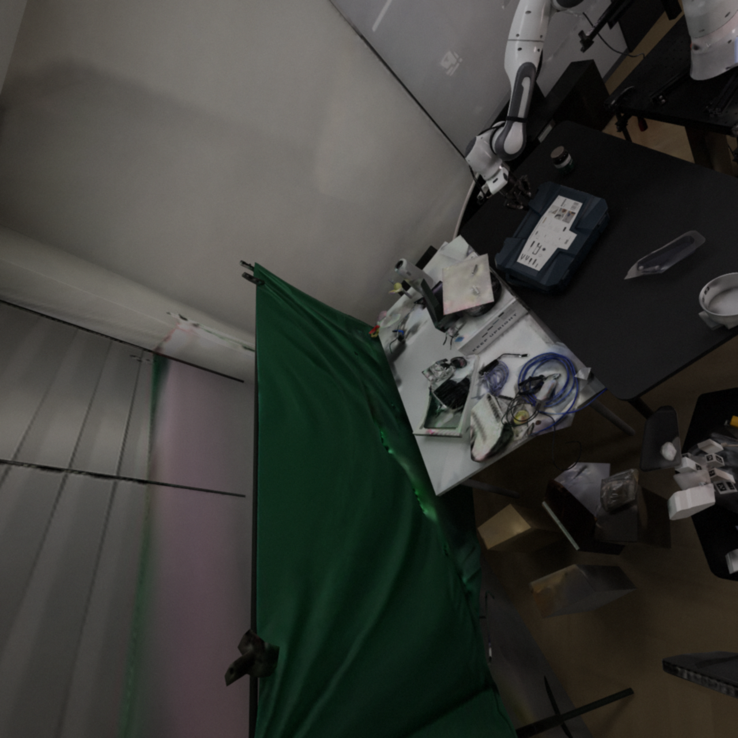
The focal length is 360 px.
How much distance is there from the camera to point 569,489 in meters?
1.41

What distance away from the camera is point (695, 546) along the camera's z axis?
4.720 ft

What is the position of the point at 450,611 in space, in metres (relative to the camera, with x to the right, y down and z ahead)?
(0.298, 0.885, 1.310)

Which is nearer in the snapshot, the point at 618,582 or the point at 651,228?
the point at 651,228

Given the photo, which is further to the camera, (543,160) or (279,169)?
(279,169)

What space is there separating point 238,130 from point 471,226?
4.615ft

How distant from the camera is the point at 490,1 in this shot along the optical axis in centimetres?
205.6

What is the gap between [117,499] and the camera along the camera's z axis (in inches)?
54.33

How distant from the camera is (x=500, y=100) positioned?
7.816 feet

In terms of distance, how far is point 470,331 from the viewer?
1.61 metres

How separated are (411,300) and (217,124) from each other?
4.723 feet

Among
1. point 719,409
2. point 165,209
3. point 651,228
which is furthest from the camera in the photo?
point 165,209

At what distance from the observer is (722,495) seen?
1.07 m

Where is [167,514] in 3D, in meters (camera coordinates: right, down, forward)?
(-0.818, 0.589, 1.458)

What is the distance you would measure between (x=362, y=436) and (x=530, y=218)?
1146 mm

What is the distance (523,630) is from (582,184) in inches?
81.35

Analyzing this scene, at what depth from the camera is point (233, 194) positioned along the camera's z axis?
2.18m
